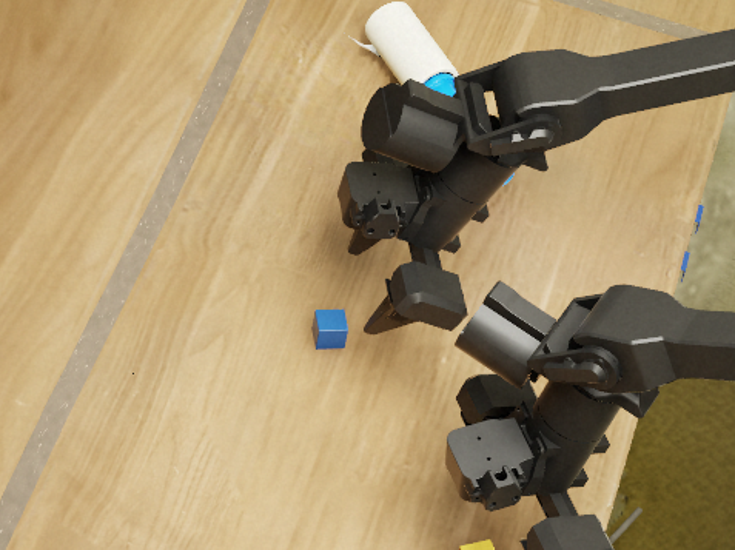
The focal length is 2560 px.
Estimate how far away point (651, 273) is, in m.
2.330
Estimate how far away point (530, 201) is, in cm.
236.8
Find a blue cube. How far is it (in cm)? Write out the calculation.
Position in the image: (333, 328)
Edges: (329, 309), (329, 349)
Span in pixels = 349 - 309 = 40 px
Real span ≈ 3.4 cm
Distance from the camera = focal length × real span / span in pixels = 2560 × 3.4 / 40 = 217.6 cm
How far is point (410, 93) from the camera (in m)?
2.010
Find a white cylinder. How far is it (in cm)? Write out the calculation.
Position in the image: (413, 40)
Edges: (386, 65), (426, 29)
Span in pixels = √((426 - 386)² + (65 - 29)²) = 54 px
Real span ≈ 5.1 cm
Distance from the camera = focal length × real span / span in pixels = 2560 × 5.1 / 54 = 241.8 cm
